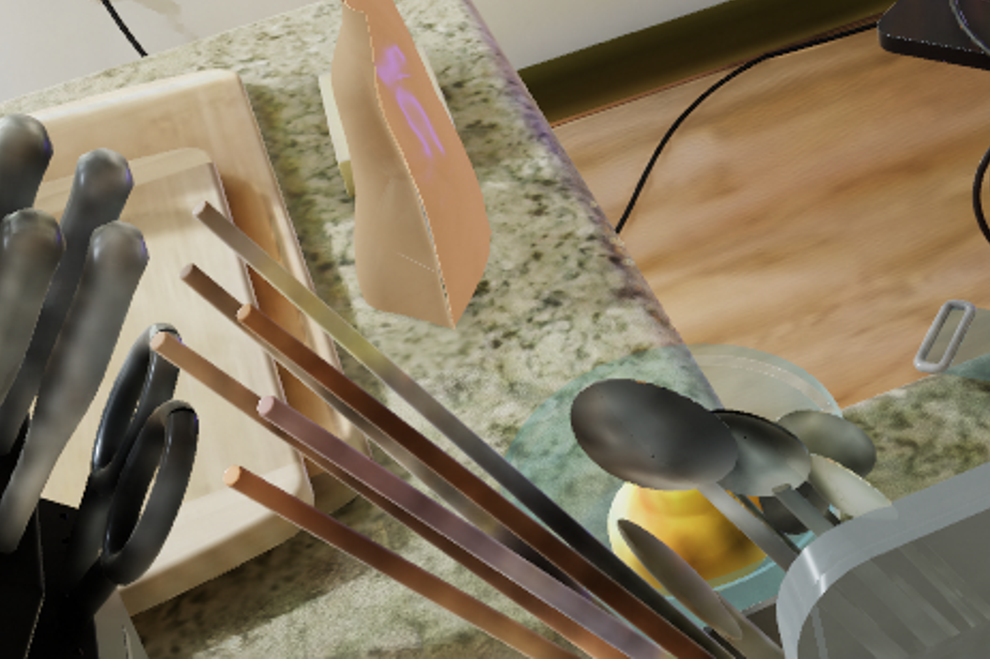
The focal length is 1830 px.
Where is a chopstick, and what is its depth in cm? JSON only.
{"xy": [612, 598], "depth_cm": 54.9}
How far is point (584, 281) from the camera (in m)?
0.941
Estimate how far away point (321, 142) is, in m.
1.101
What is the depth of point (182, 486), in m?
0.591
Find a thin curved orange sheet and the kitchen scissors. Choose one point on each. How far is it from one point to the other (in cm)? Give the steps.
Thin curved orange sheet: at (426, 182), depth ≈ 89.0 cm
Kitchen scissors: at (152, 448), depth ≈ 61.6 cm
Gap in the image plane ≈ 10.6 cm
Depth gap = 89.0 - 61.6 = 27.4 cm
Distance = sqrt(gap in the image plane^2 + depth gap^2) = sqrt(10.6^2 + 27.4^2) = 29.4 cm
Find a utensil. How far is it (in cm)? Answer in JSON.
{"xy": [657, 557], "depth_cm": 54.7}
